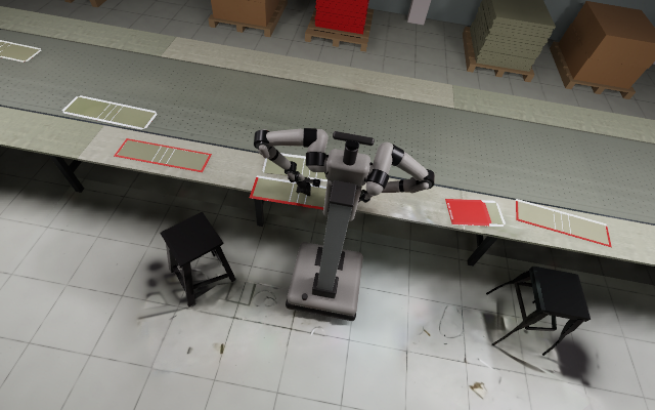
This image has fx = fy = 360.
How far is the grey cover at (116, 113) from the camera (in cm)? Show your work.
Physical size ≈ 58.5 cm
Edges: (68, 103), (151, 121)
Apparent size = sqrt((151 - 68)^2 + (121 - 103)^2) = 85 px
Depth = focal length * physical size / apparent size = 360 * 58.5 / 85 = 247.8 cm
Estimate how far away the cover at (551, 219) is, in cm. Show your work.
Physical size ≈ 56.1 cm
Edges: (515, 209), (609, 236)
Apparent size = sqrt((609 - 515)^2 + (236 - 209)^2) = 98 px
Depth = focal length * physical size / apparent size = 360 * 56.1 / 98 = 206.1 cm
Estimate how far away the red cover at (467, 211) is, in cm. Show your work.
Physical size ≈ 33.2 cm
Edges: (448, 211), (501, 213)
Apparent size = sqrt((501 - 448)^2 + (213 - 211)^2) = 53 px
Depth = focal length * physical size / apparent size = 360 * 33.2 / 53 = 225.5 cm
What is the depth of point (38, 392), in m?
2.123
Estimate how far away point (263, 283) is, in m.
2.648
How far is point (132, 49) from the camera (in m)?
2.863
